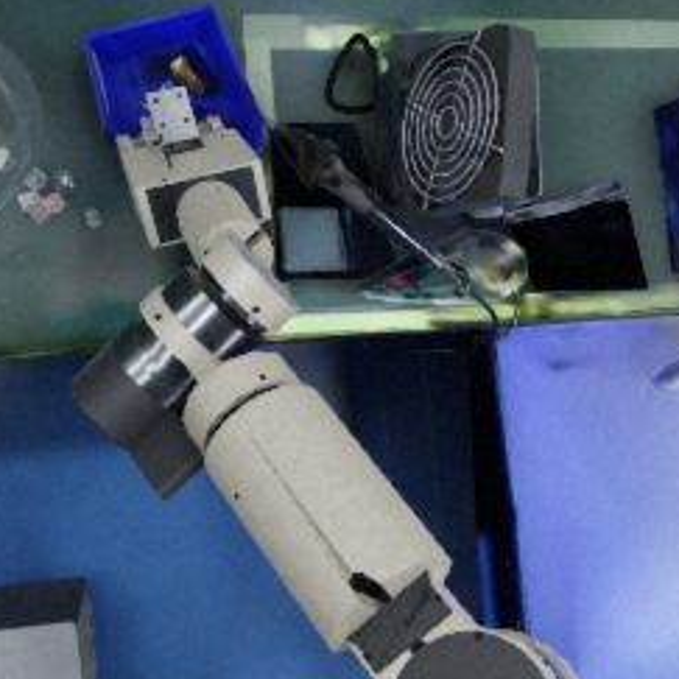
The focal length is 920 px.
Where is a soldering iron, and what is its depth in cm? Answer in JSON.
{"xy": [342, 185], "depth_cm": 75.0}
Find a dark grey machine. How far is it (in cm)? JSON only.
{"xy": [431, 93], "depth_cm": 71.6}
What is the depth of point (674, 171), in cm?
86.7
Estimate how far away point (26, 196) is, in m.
0.75
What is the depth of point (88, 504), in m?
1.50
